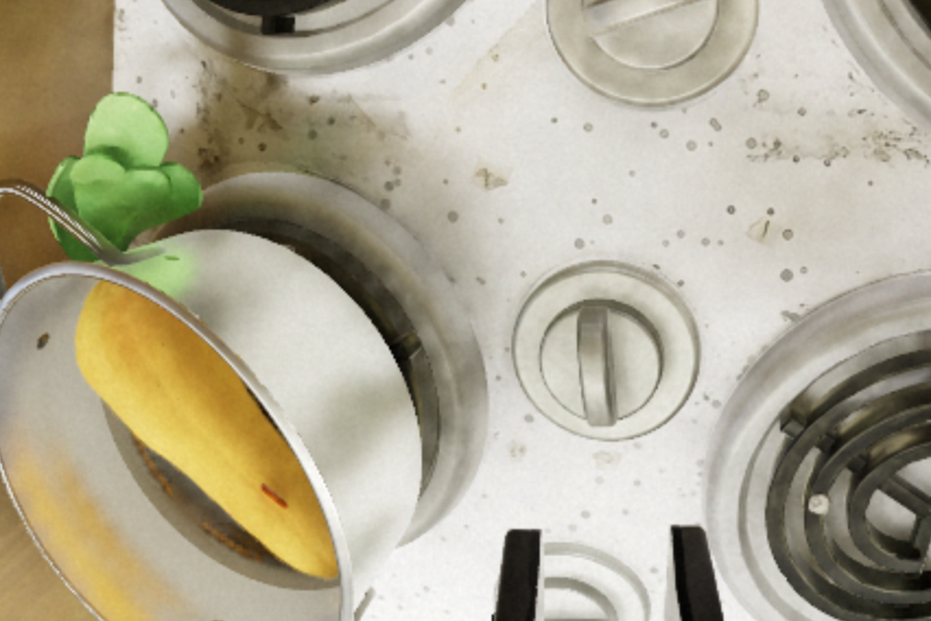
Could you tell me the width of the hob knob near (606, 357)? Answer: 34 mm
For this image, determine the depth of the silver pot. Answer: 207 mm
